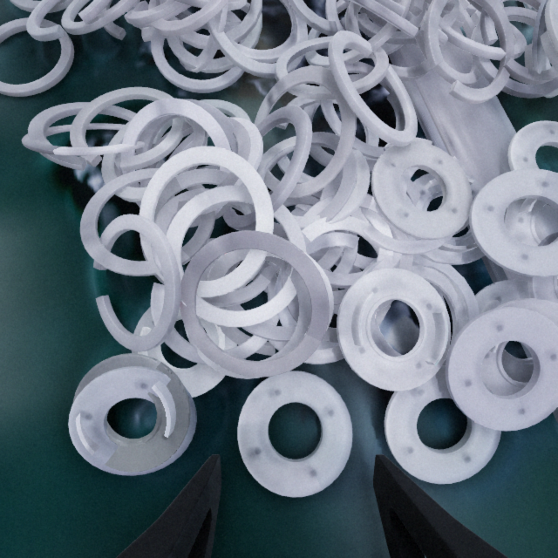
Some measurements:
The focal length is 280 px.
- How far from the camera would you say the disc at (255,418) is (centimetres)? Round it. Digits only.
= 11
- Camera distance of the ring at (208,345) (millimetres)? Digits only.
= 99
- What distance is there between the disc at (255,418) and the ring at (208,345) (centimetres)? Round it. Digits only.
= 4
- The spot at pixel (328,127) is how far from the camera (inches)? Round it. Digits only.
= 6
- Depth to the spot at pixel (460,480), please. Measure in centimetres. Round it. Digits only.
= 11
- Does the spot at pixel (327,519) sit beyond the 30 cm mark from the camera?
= no
